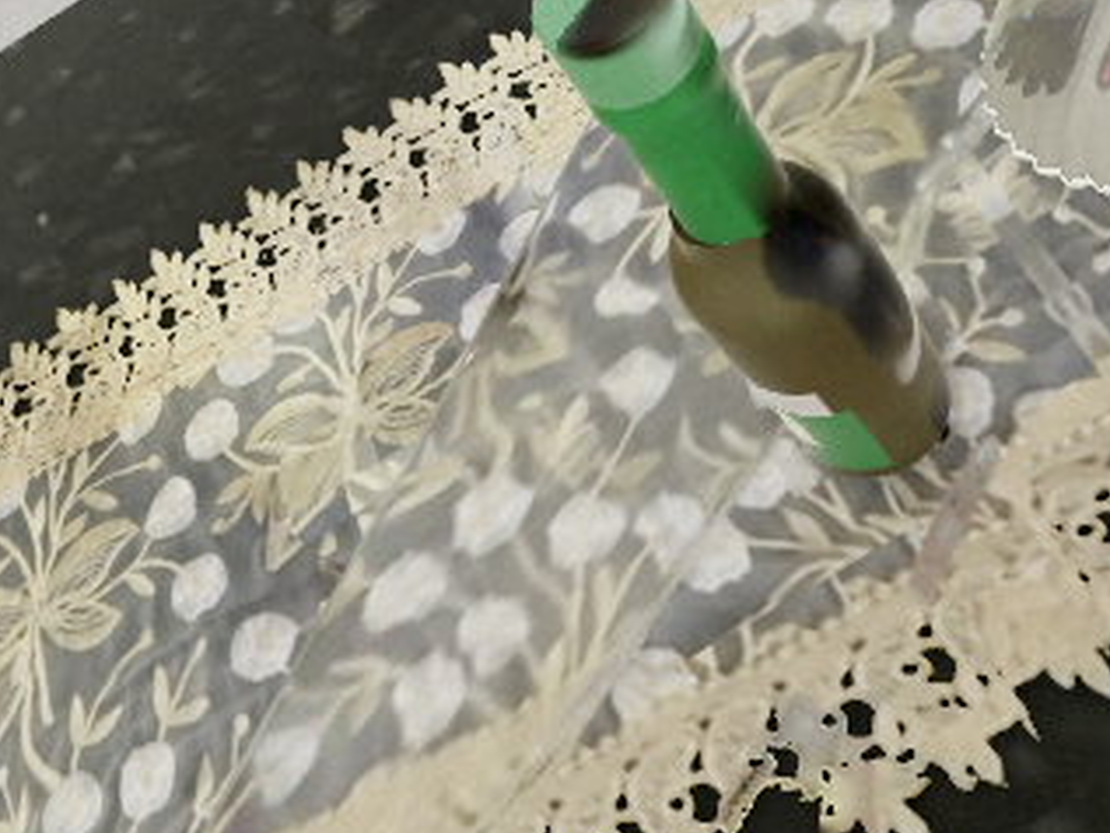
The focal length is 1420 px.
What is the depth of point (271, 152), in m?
0.66
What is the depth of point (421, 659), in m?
0.49
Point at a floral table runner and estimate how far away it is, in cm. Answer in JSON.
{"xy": [576, 495], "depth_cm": 50.4}
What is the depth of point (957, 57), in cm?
53.5
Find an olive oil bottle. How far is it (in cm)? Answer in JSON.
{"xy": [779, 274], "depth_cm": 35.9}
